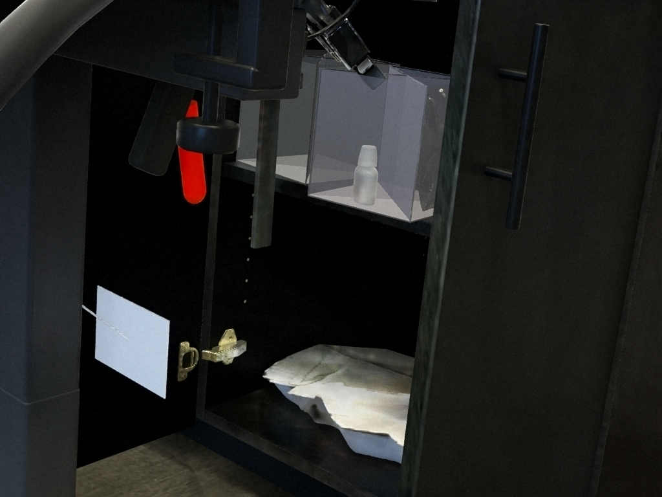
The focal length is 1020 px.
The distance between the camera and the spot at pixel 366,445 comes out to 1.38 m.
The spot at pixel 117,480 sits 1.50 m from the camera.
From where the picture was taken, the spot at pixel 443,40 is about 1.72 m away.
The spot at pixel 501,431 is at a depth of 0.92 m.
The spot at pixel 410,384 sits 1.50 m from the camera.
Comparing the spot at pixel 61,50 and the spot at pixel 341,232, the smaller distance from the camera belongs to the spot at pixel 61,50.
